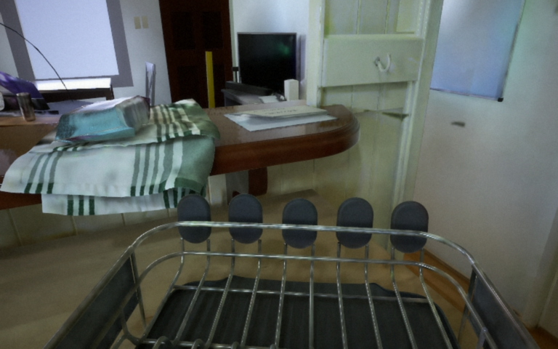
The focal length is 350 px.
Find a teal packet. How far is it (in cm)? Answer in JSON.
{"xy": [71, 131], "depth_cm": 46.1}
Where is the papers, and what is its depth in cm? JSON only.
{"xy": [246, 118], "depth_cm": 64.0}
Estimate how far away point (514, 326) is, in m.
0.241
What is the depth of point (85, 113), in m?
0.474
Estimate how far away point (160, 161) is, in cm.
46.1
